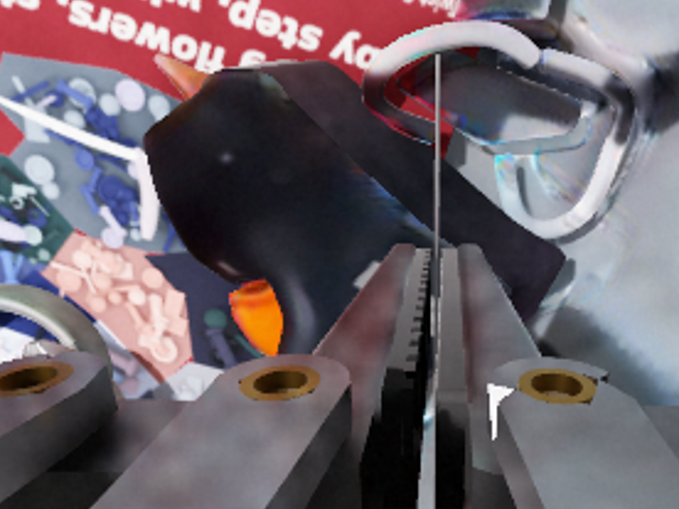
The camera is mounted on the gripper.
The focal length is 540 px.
Where along the depth axis is the surface at x=343, y=185, counting from the camera?

14.3 cm

What depth would a depth sensor at the camera report for the surface at x=40, y=234?

19.0 cm

Can you tell how far the surface at x=158, y=340 is from the camera?

19.0 cm

quick q: the surface at x=409, y=104 under 8 cm from the cam? (yes/no)

No

Find out if the surface at x=353, y=224 is farther than 30 cm from the camera
(yes/no)

No

